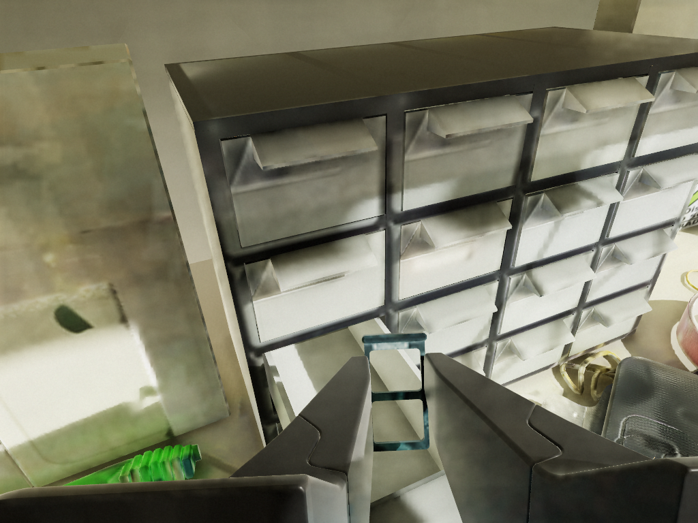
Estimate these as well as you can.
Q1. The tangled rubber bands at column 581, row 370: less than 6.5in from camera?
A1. no

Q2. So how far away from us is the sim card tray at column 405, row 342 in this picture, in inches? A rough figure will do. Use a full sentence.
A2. In this image, the depth of the sim card tray at column 405, row 342 is roughly 4in.

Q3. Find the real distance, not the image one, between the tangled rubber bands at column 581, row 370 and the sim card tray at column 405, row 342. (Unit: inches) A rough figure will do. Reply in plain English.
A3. Straight-line distance, the tangled rubber bands at column 581, row 370 to the sim card tray at column 405, row 342: 6in.

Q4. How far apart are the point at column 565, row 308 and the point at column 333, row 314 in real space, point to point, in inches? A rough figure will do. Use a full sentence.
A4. Measured in 3D, the distance from the point at column 565, row 308 to the point at column 333, row 314 is 5in.

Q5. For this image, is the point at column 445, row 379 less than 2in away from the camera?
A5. no

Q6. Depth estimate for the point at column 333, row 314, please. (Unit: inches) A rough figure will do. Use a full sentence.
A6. The camera sees the point at column 333, row 314 at a depth of 6in.

